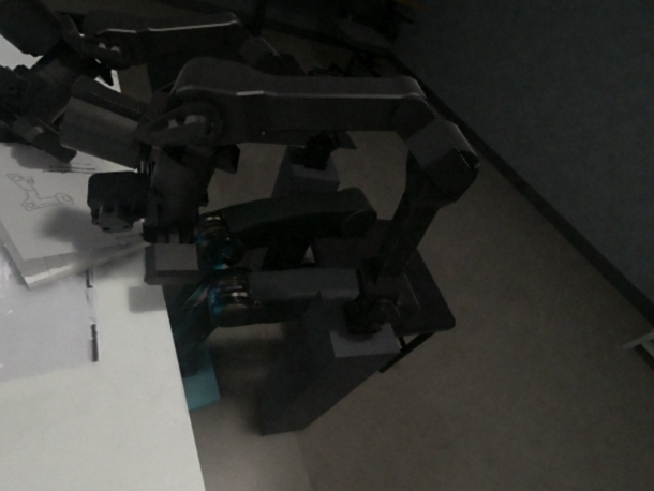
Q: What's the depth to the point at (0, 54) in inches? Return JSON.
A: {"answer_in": 24.3}
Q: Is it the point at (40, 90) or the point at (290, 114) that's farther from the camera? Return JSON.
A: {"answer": "point at (40, 90)"}
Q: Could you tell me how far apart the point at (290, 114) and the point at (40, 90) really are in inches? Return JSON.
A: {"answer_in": 15.5}
